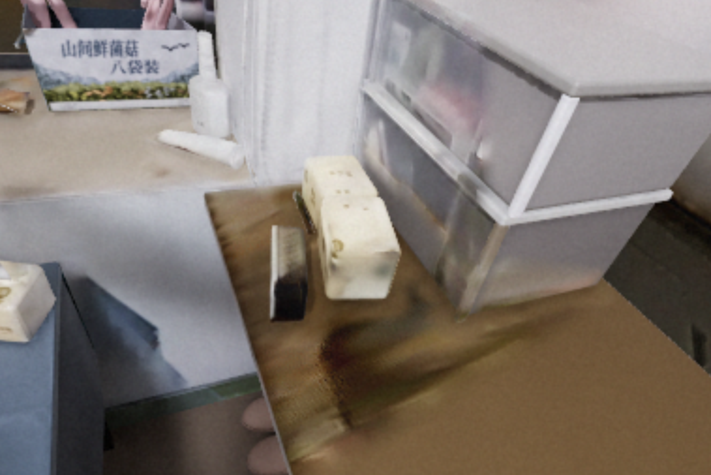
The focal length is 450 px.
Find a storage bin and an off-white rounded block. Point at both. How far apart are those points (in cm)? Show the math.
Storage bin: pixel (582, 81), depth ≈ 41.8 cm
Off-white rounded block: pixel (346, 239), depth ≈ 60.4 cm
Offset across the image ≈ 25.0 cm
Depth offset = 60.4 − 41.8 = 18.6 cm
Straight-line distance = √(offset across the image² + depth offset²) = √(25.0² + 18.6²) = 31.2 cm
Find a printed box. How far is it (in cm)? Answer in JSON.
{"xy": [79, 57], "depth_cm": 87.6}
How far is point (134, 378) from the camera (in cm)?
109.6
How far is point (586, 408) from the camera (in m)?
0.58
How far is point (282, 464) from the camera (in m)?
1.13
